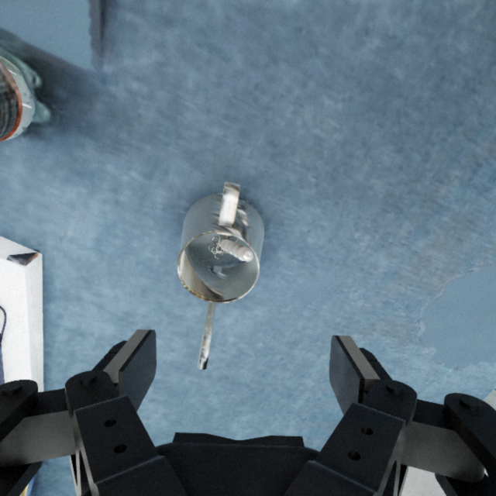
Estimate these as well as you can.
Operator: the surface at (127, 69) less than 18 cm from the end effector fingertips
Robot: Nope.
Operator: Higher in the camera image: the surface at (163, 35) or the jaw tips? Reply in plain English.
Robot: In the camera image, the surface at (163, 35) appears higher than the jaw tips.
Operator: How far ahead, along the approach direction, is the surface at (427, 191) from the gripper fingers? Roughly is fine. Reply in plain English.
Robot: The along-axis distance from the fingertips to the surface at (427, 191) works out to 18 cm.
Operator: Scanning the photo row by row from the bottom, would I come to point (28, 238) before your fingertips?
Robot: Nope.
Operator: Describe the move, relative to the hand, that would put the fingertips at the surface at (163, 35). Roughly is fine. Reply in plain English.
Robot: The end effector reaches the surface at (163, 35) with its fingertips after moving 6 cm left, 19 cm up and 14 cm forward.
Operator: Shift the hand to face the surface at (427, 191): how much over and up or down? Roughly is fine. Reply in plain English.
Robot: To aim the arm at the surface at (427, 191), jog it 17 cm right and 7 cm up.
